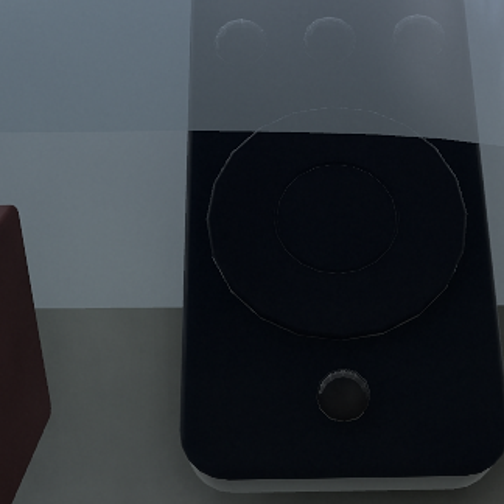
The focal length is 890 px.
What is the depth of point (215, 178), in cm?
10.9
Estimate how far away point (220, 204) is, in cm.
10.6
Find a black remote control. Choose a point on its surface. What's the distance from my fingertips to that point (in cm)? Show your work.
Where the fingertips would meet: at (309, 306), depth ≈ 8.0 cm
Black remote control: at (386, 241), depth ≈ 10.4 cm
Forward = object depth - fingertip depth = 10.4 - 8.0 = 2.4 cm
Right of the fingertips ≈ 1.0 cm
Down from the fingertips ≈ -0.8 cm
Straight-line distance = sqrt(forward^2 + right^2 + down^2) = sqrt(2.4^2 + 1.0^2 + (-0.8)^2) = 2.7 cm
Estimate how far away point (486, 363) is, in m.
0.10
